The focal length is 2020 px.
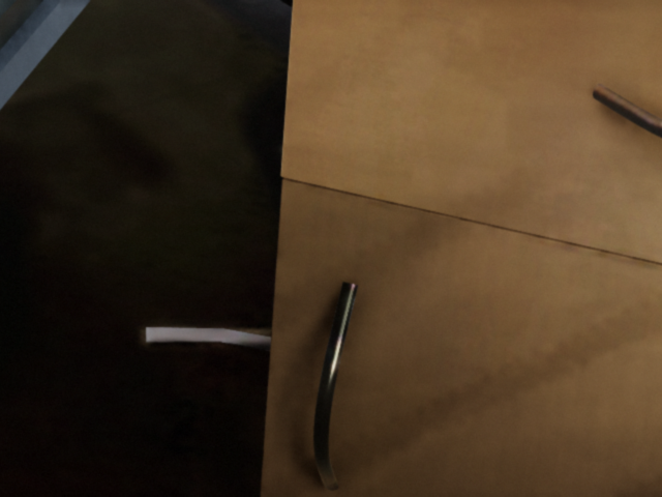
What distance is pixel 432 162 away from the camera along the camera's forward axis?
855mm

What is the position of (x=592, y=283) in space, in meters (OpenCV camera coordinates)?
(0.111, 0.015, 0.860)

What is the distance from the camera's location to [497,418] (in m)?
0.911

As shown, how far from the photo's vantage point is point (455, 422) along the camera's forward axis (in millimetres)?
919

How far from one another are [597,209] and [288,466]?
21.5cm

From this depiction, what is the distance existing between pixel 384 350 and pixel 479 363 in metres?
0.044

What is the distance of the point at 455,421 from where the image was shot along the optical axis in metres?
0.919

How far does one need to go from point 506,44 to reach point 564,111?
0.121ft

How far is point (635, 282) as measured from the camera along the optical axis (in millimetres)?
854

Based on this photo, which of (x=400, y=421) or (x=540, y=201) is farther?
(x=400, y=421)

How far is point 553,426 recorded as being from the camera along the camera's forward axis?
90.3 cm

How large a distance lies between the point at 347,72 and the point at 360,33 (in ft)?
0.065

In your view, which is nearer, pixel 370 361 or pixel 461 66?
pixel 461 66

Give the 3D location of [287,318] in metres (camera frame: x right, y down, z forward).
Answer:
(-0.020, 0.032, 0.919)

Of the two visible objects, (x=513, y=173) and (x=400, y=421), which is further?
(x=400, y=421)

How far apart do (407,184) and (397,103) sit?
39mm

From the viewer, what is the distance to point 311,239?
894 mm

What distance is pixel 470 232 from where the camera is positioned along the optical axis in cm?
86.7

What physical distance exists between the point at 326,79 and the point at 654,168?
14.2 cm

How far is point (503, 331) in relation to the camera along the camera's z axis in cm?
88.7

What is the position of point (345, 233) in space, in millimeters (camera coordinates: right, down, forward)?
(7, -7, 887)
